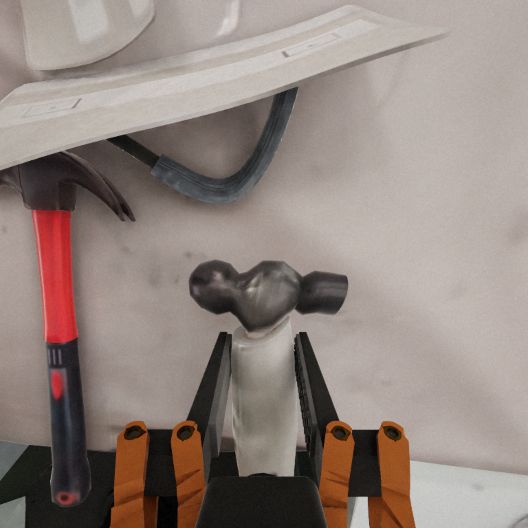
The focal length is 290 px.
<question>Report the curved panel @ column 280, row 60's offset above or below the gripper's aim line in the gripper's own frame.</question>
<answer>Up 6.2 in.</answer>
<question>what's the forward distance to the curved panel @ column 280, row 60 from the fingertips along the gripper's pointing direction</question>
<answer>~1.3 in.</answer>
